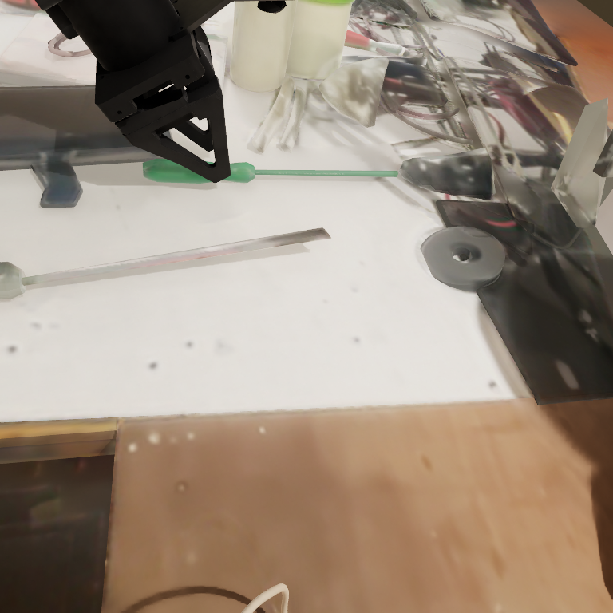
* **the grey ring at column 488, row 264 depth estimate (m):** 0.38
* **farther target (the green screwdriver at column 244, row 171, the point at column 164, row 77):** green screwdriver at column 244, row 171
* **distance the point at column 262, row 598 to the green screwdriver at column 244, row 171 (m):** 0.31
